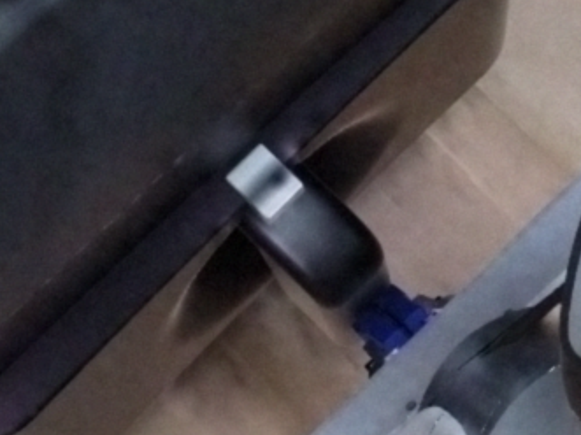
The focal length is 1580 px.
What is the distance between the camera and the surface at (57,125)? Reply in plain English.
=> The depth is 44.9 centimetres.
So how far away from us is the surface at (16,113) in this picture? Reply in plain English.
=> I'd estimate 43.5 centimetres.
distance camera the surface at (490,267)
Reply in plain English.
=> 55.6 centimetres.
